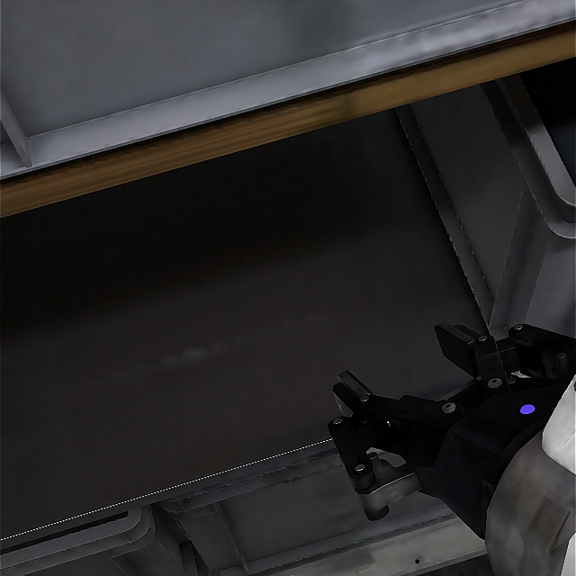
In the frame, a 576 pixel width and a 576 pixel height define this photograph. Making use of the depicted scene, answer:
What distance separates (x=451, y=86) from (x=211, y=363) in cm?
54.3

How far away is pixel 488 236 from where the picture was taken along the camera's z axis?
943 mm

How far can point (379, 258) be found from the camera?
1040mm

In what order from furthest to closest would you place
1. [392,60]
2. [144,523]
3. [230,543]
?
[230,543]
[144,523]
[392,60]

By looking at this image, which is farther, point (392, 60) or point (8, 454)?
point (8, 454)

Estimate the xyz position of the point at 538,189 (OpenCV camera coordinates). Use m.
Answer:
(0.182, -0.072, 0.735)

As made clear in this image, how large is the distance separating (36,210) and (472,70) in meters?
0.70

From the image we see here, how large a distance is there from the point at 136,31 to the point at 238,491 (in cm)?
67.9

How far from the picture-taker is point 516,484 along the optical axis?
14.69 inches

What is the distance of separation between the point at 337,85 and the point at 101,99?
0.11 metres

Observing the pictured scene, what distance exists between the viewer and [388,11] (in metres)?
0.46

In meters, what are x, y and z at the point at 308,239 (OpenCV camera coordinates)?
(0.021, -0.050, 1.056)

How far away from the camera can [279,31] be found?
453 millimetres

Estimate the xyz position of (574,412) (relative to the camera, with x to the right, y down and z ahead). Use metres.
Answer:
(0.105, 0.046, 0.370)

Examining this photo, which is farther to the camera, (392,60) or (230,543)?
(230,543)

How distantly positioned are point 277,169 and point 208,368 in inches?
9.47

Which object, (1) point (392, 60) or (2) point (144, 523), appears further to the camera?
(2) point (144, 523)

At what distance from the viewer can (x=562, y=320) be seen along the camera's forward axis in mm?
894

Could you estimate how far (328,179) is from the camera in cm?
108.8

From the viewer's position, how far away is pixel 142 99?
1.532ft

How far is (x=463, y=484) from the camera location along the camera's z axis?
16.73 inches

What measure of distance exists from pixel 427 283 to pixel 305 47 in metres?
0.58

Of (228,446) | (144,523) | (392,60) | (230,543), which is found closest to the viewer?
(392,60)
